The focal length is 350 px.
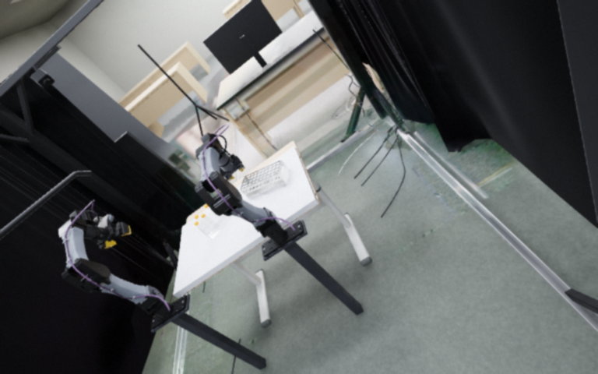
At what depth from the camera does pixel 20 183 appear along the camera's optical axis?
2.10 meters

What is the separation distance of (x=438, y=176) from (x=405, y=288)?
28.34 inches

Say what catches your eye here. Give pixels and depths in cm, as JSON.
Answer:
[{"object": "metal tube rack", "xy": [257, 190], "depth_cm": 176.1}, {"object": "clear plastic tube rack", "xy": [220, 221], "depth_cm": 174.0}]

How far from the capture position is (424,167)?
2161 mm

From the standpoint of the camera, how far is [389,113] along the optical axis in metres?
2.46

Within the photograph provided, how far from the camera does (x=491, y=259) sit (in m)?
1.56

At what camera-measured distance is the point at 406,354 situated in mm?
1508

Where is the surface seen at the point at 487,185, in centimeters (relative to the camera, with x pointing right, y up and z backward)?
(98.2, 0.6, -181.6)

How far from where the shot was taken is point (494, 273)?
4.964ft

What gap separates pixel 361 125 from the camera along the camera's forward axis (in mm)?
2894

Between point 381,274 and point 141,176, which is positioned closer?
point 381,274

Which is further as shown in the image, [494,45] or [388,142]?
[388,142]

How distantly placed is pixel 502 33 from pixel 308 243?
66.31 inches

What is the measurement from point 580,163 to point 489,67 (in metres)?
0.41

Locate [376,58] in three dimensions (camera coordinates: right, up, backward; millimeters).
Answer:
(468, 773, -2108)

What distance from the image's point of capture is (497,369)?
1287 millimetres

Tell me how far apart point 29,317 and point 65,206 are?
74.4 centimetres

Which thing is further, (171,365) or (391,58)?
(171,365)
